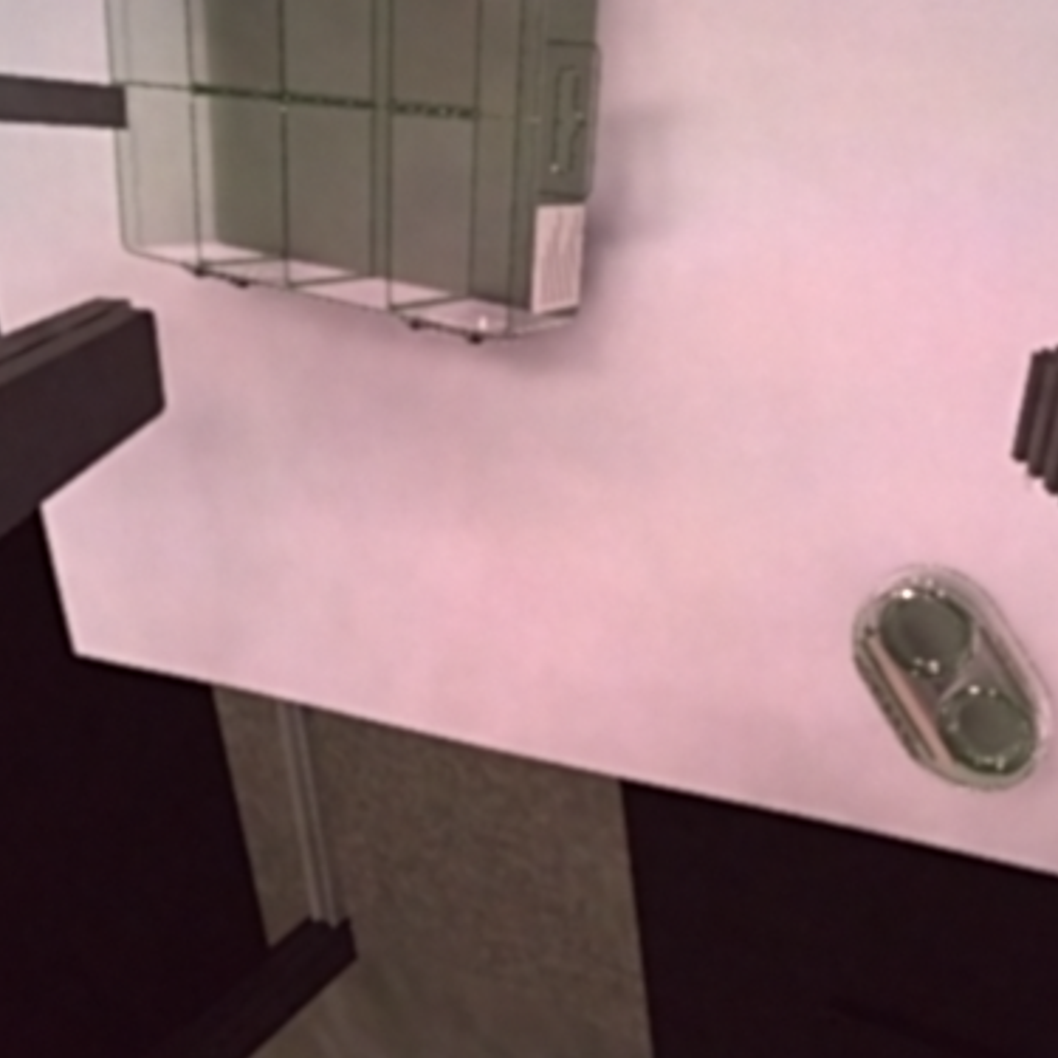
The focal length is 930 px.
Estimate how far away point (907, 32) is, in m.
0.24
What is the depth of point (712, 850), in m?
0.72
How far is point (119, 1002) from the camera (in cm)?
129.2
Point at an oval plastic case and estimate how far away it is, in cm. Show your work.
Pixel: (955, 664)
Edges: (886, 724), (1018, 641)
Span in pixels = √((1018 - 886)² + (724 - 641)²) = 156 px
Actual span ≈ 4.3 cm
Depth = focal length × actual span / span in pixels = 930 × 4.3 / 156 = 25.6 cm
